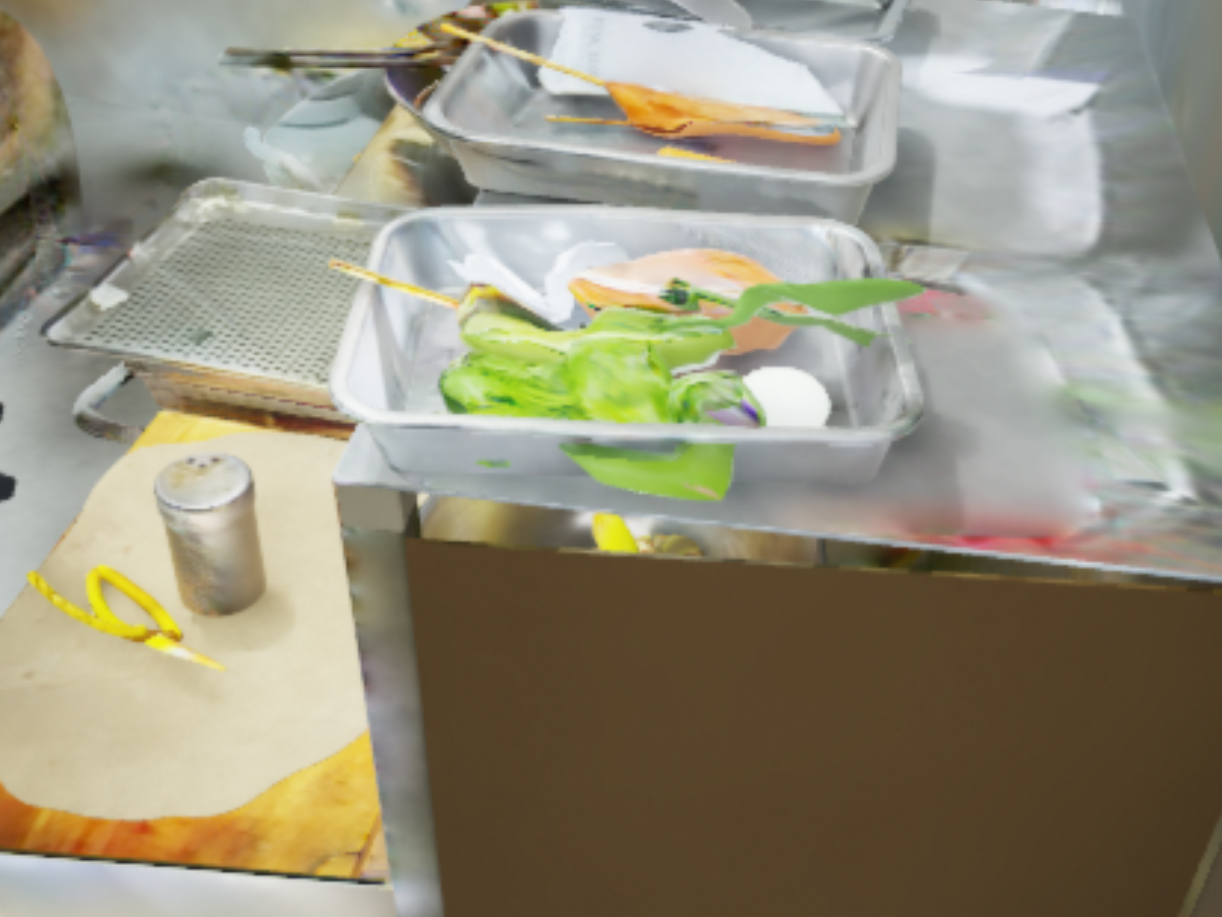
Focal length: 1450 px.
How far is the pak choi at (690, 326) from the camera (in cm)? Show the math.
Physical size ≈ 4.3 cm
Endpoints: (690, 283), (690, 369)
Size in the image = 369 - 283 = 86 px
Depth = focal length × physical size / size in the image = 1450 × 4.3 / 86 = 72.5 cm
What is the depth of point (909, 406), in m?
0.658
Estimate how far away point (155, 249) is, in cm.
140.5
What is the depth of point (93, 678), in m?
1.024
